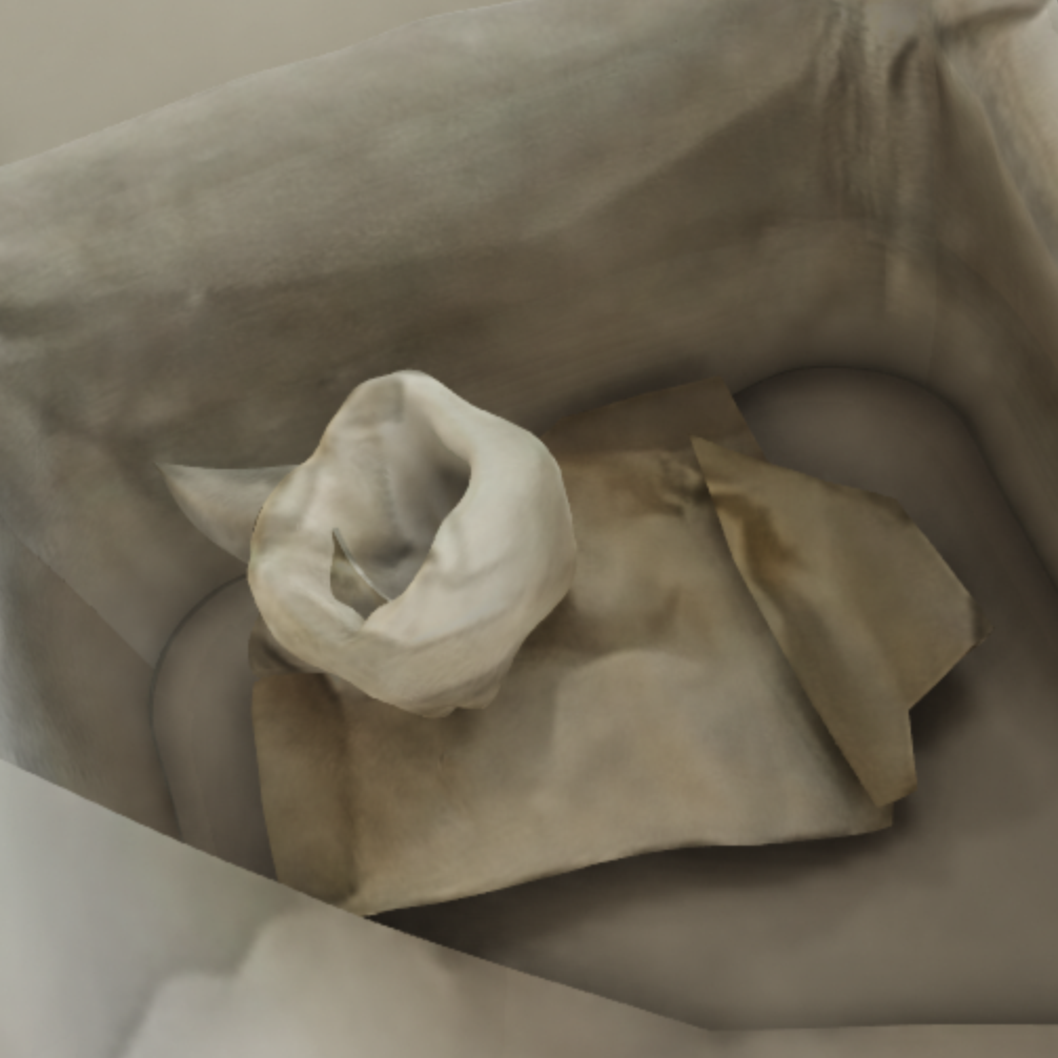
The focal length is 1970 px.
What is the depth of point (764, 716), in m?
0.23
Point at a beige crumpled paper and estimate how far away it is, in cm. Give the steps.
Pixel: (903, 636)
Opposite edges: (772, 630), (925, 537)
Size in the image = √((925 − 772)² + (630 − 537)²) = 179 px
Actual size ≈ 2.1 cm
Distance = focal length × actual size ÷ size in the image = 1970 × 2.1 ÷ 179 = 23.1 cm
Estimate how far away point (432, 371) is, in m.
0.24
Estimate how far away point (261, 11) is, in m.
0.33
